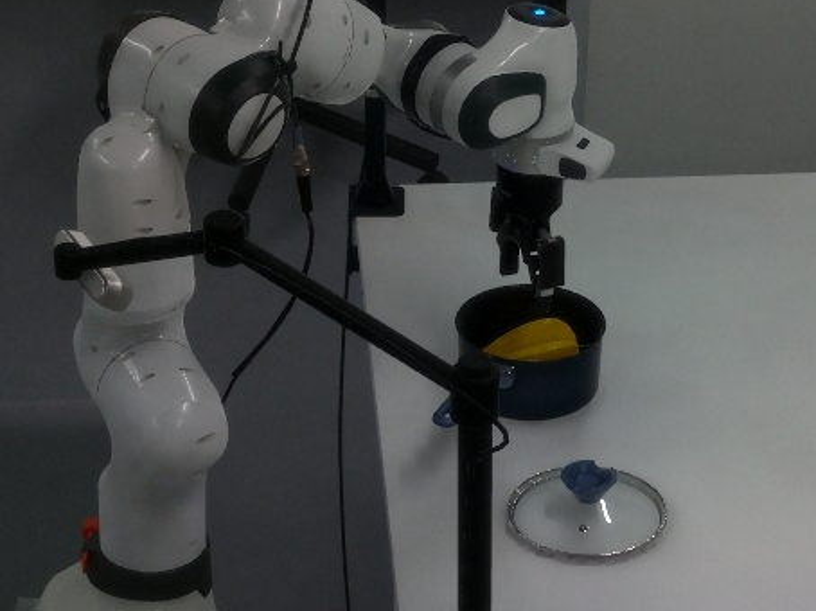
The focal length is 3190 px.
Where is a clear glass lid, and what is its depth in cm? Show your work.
Pixel: (550, 502)
Endpoints: (506, 510), (666, 510)
Apparent size = 666 − 506 = 160 px
Real size ≈ 17.3 cm
Distance = focal length × real size ÷ apparent size = 3190 × 17.3 ÷ 160 = 344.9 cm
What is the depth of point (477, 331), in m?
3.70
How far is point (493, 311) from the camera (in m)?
3.70
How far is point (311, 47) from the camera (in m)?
3.14
